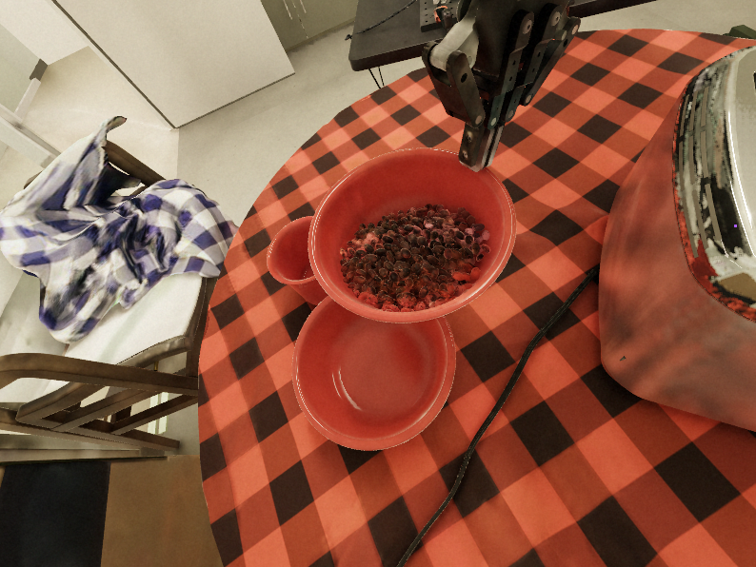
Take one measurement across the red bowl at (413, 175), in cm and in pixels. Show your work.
True size ≈ 16.0 cm
Edges: (309, 260), (514, 209)
Size in the image = √((514 − 309)² + (260 − 209)²) = 211 px
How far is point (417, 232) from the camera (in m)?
0.287
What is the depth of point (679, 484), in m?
0.263
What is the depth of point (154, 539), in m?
0.602
